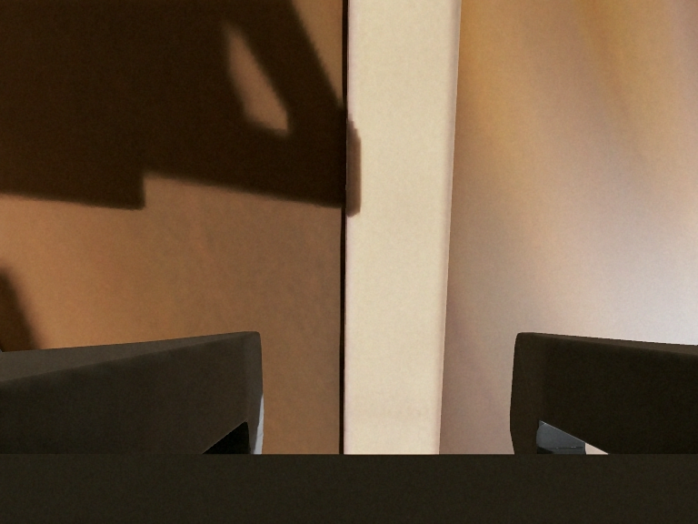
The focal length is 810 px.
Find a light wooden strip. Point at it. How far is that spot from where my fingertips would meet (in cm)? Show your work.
Where the fingertips would meet: at (386, 379), depth ≈ 10.9 cm
Light wooden strip: at (386, 108), depth ≈ 13.7 cm
Forward = object depth - fingertip depth = 13.7 - 10.9 = 2.8 cm
Right of the fingertips ≈ 0.1 cm
Down from the fingertips ≈ -4.2 cm
Distance = sqrt(forward^2 + right^2 + down^2) = sqrt(2.8^2 + 0.1^2 + (-4.2)^2) = 5.0 cm
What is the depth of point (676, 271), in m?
0.148
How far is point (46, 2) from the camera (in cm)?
13.3
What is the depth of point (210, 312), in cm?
15.0
